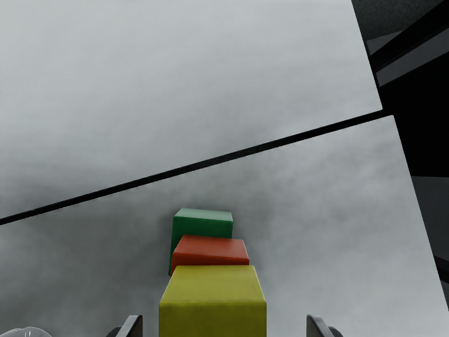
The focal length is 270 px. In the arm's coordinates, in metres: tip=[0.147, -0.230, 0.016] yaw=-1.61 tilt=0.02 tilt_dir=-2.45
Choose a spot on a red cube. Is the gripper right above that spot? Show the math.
Red cube: at (234, 253)
Where the gripper would land: (224, 304)
Error right in the image ≈ 0.007 m
Error up in the image ≈ 0.029 m
Image right, in the arm's axes = (cos(yaw), sin(yaw)) = (cos(-1.61), sin(-1.61)) = (-0.039, -0.999)
Image up, in the arm's axes = (-sin(yaw), cos(yaw)) = (0.999, -0.039)
Move = error right * image right + error up * image up = 0.007 * (-0.039, -0.999) + 0.029 * (0.999, -0.039) = (0.029, -0.008) m
New position = tip + move = (0.147, -0.230) + (0.029, -0.008) = (0.176, -0.238) m
Distance to move = sqrt(0.029^2 + (-0.008)^2) = 0.030 m
Lined up (within 0.02 m)? 0.030 >= 0.02, so no
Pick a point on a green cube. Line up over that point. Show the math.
Green cube: at (210, 226)
Where the gripper would land: (224, 304)
Error right in the image ≈ -0.011 m
Error up in the image ≈ 0.039 m
Image right, in the arm's axes = (cos(yaw), sin(yaw)) = (cos(-1.61), sin(-1.61)) = (-0.039, -0.999)
Image up, in the arm's axes = (-sin(yaw), cos(yaw)) = (0.999, -0.039)
Move = error right * image right + error up * image up = -0.011 * (-0.039, -0.999) + 0.039 * (0.999, -0.039) = (0.039, 0.009) m
New position = tip + move = (0.147, -0.230) + (0.039, 0.009) = (0.186, -0.221) m
Distance to move = sqrt(0.039^2 + 0.009^2) = 0.040 m
Already lined up (within 0.02 m)? 0.040 >= 0.02, so no
